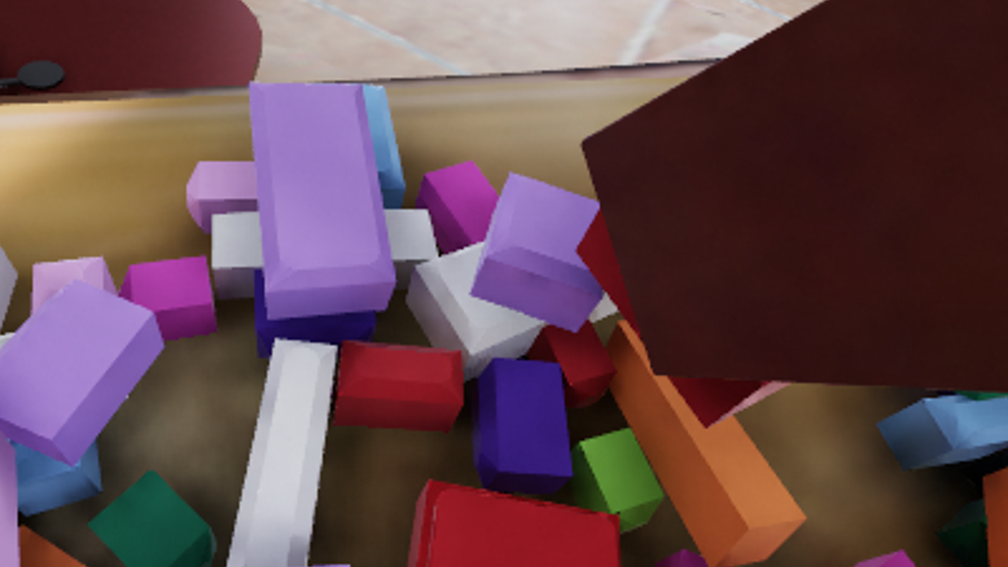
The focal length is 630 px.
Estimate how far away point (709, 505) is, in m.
0.074
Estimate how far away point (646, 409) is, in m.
0.086
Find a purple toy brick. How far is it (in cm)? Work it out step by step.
Pixel: (522, 401)
Edges: (521, 360), (521, 493)
Apparent span = 493 − 360 = 133 px
Actual span ≈ 1.8 cm
Depth = focal length × actual span ÷ apparent span = 630 × 1.8 ÷ 133 = 8.5 cm
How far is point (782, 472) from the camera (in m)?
0.096
